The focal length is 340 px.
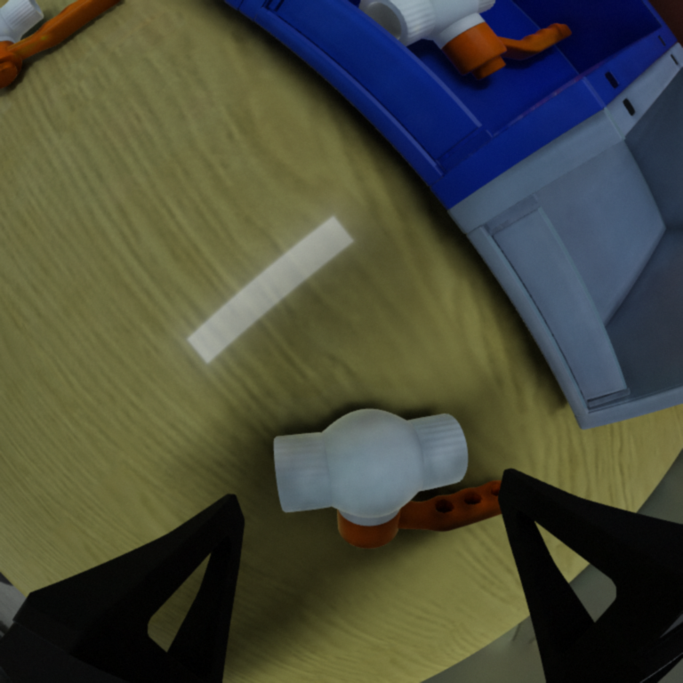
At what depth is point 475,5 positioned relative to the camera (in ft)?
0.289

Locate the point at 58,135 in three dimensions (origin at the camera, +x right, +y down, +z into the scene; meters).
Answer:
(-0.141, -0.103, 0.106)

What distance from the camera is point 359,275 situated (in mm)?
136

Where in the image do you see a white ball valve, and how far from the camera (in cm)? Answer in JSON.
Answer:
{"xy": [353, 469], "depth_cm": 10.6}

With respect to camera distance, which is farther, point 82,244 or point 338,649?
point 338,649

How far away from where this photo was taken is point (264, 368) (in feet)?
0.447

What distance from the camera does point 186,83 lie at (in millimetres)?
113

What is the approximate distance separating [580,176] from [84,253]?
253 millimetres

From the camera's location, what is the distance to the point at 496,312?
146mm

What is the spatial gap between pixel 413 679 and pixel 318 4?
44.0 cm

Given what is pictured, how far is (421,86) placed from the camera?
88 mm

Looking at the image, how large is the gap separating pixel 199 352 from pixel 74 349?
6.5 cm

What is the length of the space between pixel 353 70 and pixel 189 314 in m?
0.113

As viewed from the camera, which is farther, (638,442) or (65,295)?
(638,442)

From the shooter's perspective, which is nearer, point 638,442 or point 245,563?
point 245,563

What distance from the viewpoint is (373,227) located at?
13.4 cm

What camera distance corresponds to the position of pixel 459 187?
0.337 feet

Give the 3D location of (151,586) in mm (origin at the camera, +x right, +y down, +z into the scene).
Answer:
(-39, 51, 50)
